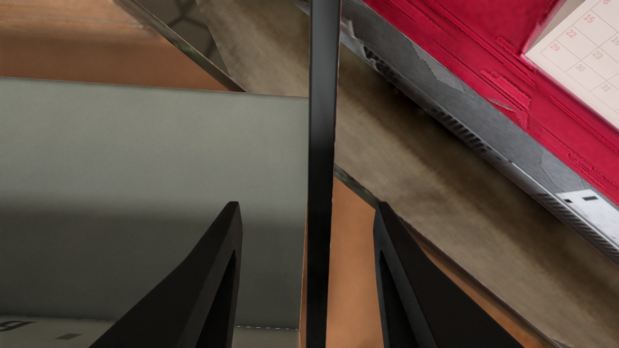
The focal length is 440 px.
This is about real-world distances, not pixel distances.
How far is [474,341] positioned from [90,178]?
30.0cm

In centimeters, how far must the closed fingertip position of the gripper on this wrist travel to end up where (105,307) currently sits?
23.1

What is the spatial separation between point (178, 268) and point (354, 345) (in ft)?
0.990

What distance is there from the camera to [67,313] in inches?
12.06

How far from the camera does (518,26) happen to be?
1.234 ft

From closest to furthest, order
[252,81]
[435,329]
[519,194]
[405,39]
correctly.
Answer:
[435,329], [405,39], [519,194], [252,81]

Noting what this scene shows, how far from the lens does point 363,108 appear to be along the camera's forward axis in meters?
0.569

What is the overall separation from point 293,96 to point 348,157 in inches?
20.07

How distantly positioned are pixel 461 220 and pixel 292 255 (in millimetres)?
373

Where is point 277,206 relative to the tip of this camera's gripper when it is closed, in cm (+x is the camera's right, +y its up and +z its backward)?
(-2.2, -1.0, -17.6)

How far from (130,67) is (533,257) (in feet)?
1.671

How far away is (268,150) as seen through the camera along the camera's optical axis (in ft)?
1.059

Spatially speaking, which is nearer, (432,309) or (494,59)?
(432,309)

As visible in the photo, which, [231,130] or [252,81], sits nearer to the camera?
[231,130]

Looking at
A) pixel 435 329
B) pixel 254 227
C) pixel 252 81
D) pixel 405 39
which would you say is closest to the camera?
pixel 435 329

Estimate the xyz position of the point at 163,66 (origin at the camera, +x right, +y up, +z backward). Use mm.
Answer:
(-128, 94, -388)

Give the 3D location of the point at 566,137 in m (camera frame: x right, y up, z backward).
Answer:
(0.221, 0.031, -0.381)

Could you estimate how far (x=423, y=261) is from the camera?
0.350 feet

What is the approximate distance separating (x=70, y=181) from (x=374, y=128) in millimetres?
373

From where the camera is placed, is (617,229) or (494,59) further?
(617,229)

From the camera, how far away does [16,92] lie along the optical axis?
1.049 ft

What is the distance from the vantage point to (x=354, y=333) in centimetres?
37.2

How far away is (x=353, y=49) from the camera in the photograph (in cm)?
53.1

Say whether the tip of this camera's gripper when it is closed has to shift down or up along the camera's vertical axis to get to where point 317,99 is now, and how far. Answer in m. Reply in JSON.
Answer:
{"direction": "up", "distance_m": 0.033}

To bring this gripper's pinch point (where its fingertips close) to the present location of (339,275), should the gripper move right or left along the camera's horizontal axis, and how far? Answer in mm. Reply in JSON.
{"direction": "right", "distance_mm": 26}

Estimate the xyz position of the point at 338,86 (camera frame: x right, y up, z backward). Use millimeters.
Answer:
(38, 112, -571)

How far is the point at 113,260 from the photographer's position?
0.311m
